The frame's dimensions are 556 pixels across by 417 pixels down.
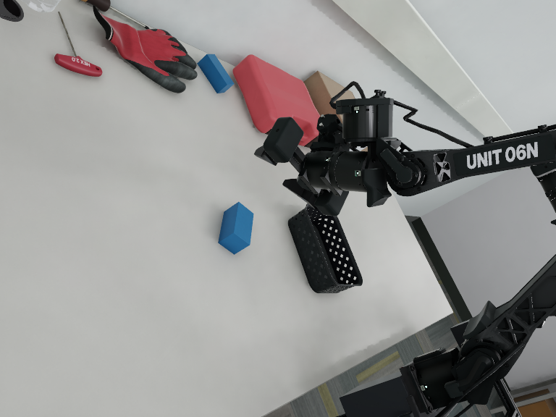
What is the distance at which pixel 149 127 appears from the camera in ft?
2.694

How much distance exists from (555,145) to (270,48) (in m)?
0.859

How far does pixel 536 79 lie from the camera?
2215mm

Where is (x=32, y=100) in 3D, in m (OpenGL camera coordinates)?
(-0.343, 0.152, -0.650)

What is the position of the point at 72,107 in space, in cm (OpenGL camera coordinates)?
(-31.1, 15.3, -70.1)

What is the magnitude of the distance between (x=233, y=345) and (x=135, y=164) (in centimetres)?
32.6

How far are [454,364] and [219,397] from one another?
1.042 feet

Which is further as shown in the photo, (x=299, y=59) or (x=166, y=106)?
(x=299, y=59)

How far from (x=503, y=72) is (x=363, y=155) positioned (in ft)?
5.472

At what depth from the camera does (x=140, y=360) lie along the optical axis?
578 mm

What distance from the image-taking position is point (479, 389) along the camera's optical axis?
567mm

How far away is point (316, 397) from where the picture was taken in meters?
2.032

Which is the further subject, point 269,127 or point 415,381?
point 269,127

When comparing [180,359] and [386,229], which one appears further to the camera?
[386,229]

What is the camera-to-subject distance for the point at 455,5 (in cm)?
137.2

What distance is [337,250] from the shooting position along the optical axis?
1084 millimetres

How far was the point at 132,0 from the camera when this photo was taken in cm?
92.0

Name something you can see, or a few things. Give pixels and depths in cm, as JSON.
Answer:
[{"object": "blue block", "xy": [234, 218], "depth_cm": 82.1}, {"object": "black basket", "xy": [317, 271], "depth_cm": 96.2}]
